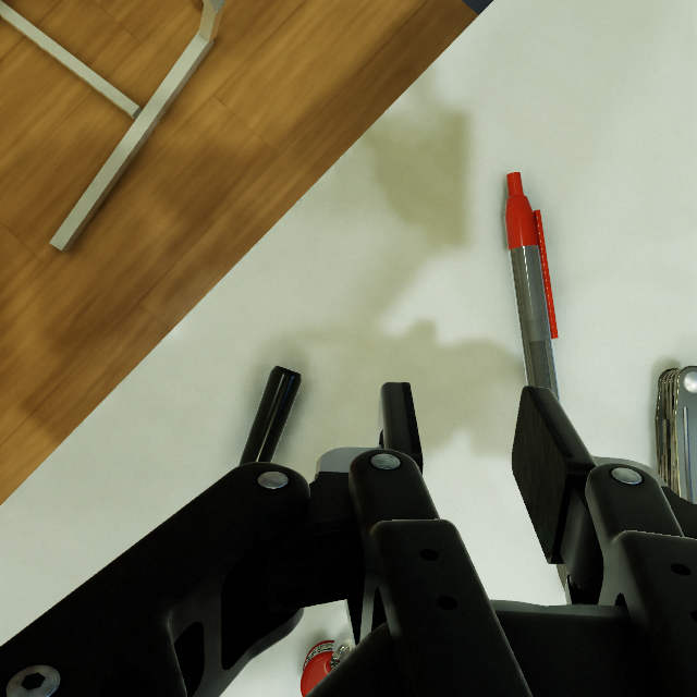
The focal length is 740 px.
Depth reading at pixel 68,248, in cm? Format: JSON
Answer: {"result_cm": 98.2}
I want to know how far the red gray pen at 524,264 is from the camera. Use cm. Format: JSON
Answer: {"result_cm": 24.7}
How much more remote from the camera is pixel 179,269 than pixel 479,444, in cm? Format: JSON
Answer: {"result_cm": 73.5}
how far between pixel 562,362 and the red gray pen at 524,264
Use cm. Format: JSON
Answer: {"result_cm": 3.7}
